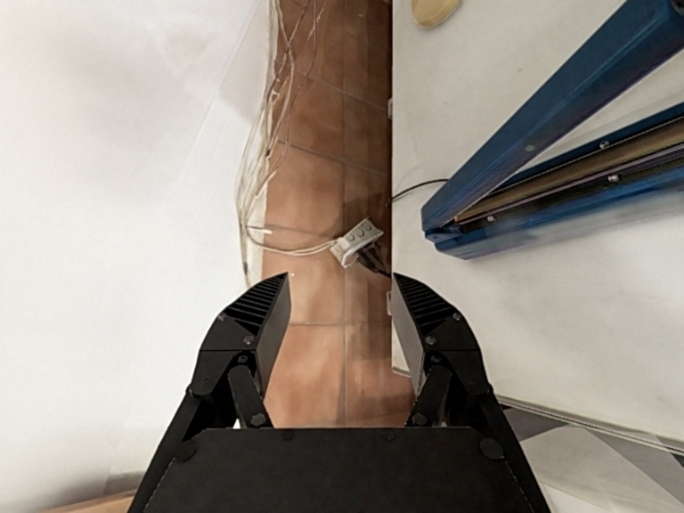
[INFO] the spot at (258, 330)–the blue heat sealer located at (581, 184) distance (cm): 31
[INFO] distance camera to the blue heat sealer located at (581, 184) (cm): 29
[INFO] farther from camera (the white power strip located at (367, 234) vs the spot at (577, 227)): white power strip located at (367, 234)
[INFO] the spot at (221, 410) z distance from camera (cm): 11
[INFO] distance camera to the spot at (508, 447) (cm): 9
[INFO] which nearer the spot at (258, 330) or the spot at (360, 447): spot at (360, 447)
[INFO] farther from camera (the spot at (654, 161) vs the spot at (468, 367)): spot at (654, 161)
